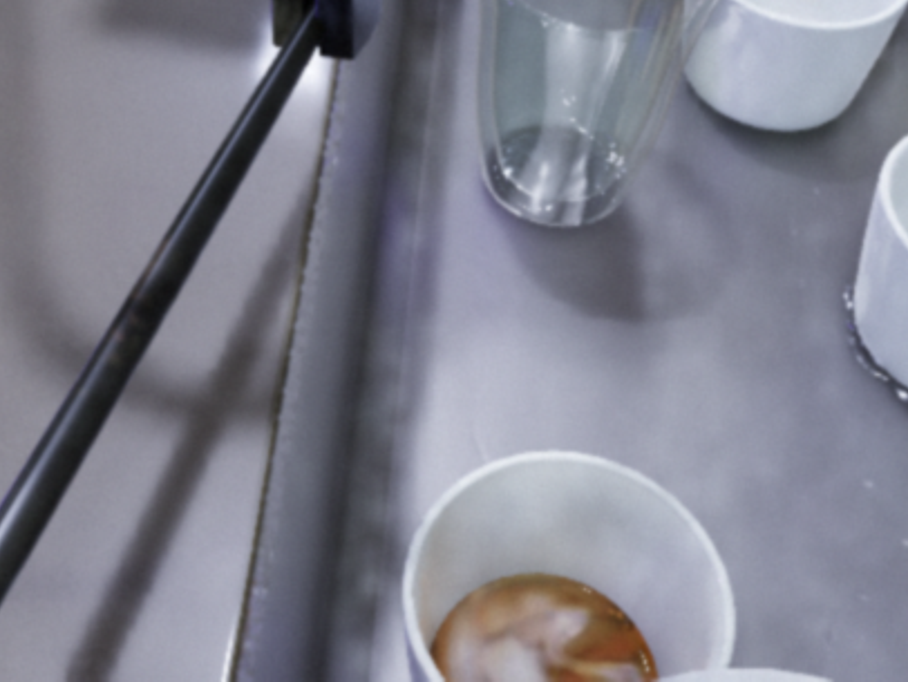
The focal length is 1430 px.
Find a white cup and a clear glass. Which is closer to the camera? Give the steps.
White cup: at (830, 14), depth ≈ 63.3 cm
Clear glass: at (638, 5), depth ≈ 54.7 cm
Compare the depths: 54.7 < 63.3
Answer: clear glass
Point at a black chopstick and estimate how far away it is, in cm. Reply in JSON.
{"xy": [70, 434], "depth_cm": 21.5}
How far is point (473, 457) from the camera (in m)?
0.488
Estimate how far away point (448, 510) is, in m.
0.399
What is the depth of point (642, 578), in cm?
42.4
